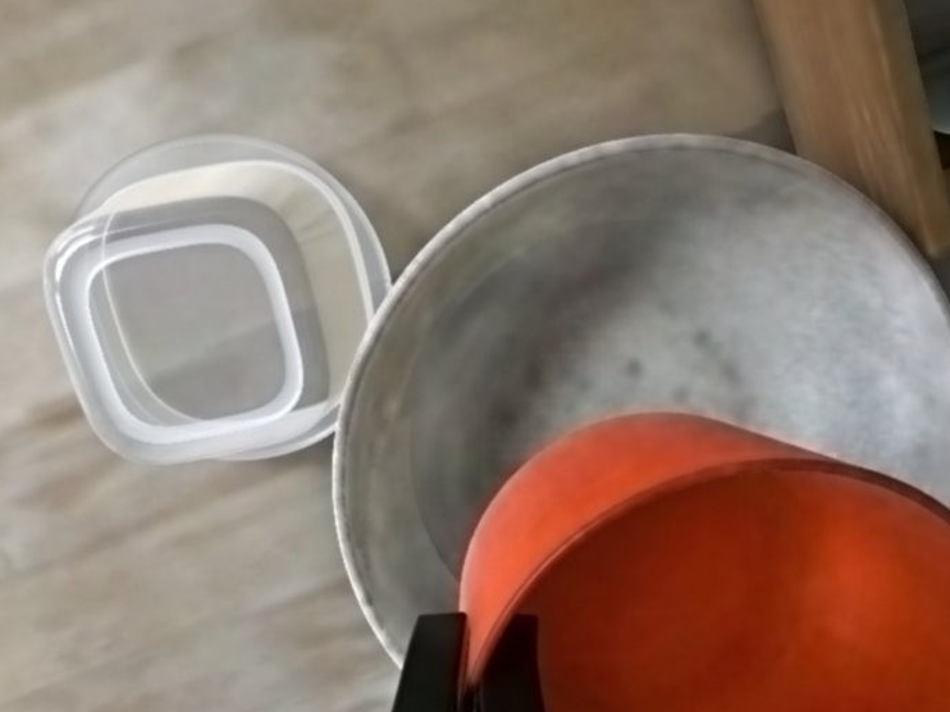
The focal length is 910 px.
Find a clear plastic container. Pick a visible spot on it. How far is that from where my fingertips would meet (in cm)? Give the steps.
Where the fingertips would meet: at (476, 681), depth ≈ 12.7 cm
Clear plastic container: at (195, 239), depth ≈ 16.4 cm
Ahead = object depth − fingertip depth = 16.4 − 12.7 = 3.7 cm
Right of the fingertips ≈ -5.2 cm
Down from the fingertips ≈ -7.1 cm
Straight-line distance = √(ahead² + right² + down²) = √(3.7² + (-5.2)² + (-7.1)²) = 9.5 cm
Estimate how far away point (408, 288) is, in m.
0.18
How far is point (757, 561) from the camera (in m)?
0.16
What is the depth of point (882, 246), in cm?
19.4
